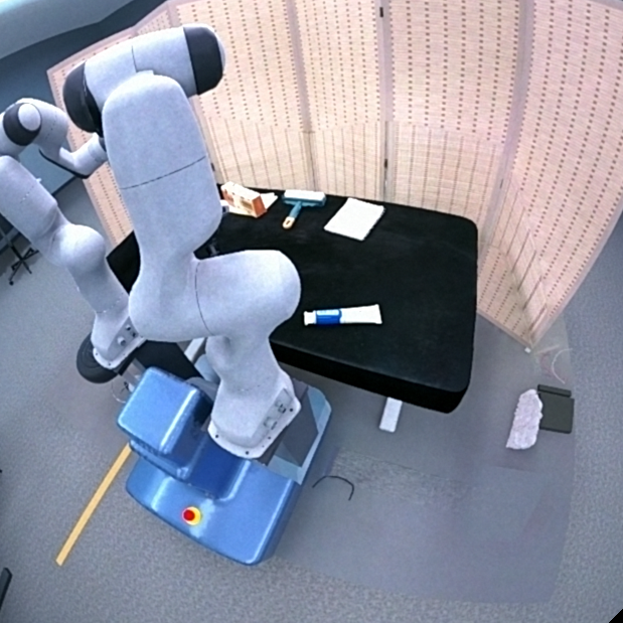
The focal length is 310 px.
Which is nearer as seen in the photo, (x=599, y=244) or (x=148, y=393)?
(x=148, y=393)

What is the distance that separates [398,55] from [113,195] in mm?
1785

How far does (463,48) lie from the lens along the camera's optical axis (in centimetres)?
69.9

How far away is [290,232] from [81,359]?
109.2cm

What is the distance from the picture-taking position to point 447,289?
2.739 ft

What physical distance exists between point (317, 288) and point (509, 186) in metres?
0.941

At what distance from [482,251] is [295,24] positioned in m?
1.409

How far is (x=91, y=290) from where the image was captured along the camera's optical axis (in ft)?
2.103

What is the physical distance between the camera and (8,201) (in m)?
0.375

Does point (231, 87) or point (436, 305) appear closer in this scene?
point (436, 305)

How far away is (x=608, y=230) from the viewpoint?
29.47 inches

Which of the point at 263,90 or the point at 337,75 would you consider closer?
the point at 337,75

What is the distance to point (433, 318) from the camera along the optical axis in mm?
779

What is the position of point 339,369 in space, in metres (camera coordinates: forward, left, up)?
(0.744, -0.069, -0.142)

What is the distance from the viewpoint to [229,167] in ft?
4.502

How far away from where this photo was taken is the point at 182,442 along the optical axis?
25.92 inches

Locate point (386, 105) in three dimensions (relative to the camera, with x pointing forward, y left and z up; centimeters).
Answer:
(95.9, -29.3, 76.9)
